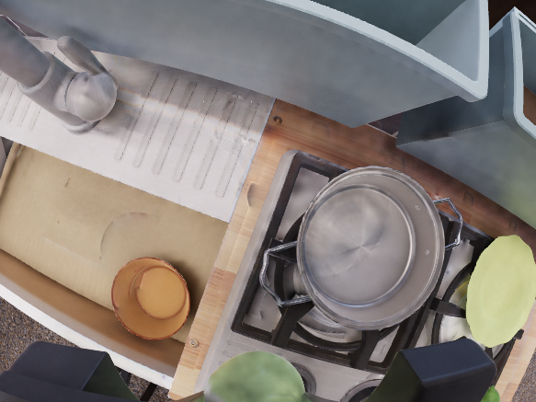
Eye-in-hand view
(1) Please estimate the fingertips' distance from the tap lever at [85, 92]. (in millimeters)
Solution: 212 mm
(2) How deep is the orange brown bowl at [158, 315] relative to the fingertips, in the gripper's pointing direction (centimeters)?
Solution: 16.2 cm
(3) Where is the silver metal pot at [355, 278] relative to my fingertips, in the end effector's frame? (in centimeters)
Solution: Right 7.1 cm, up 3.5 cm, forward 6.8 cm
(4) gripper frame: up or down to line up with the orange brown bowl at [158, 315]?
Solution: Down
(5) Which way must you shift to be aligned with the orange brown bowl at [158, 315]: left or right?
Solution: Left
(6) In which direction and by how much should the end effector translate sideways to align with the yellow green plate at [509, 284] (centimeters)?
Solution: Right 22.4 cm
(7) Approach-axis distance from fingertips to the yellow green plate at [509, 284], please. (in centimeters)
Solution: 6.0 cm
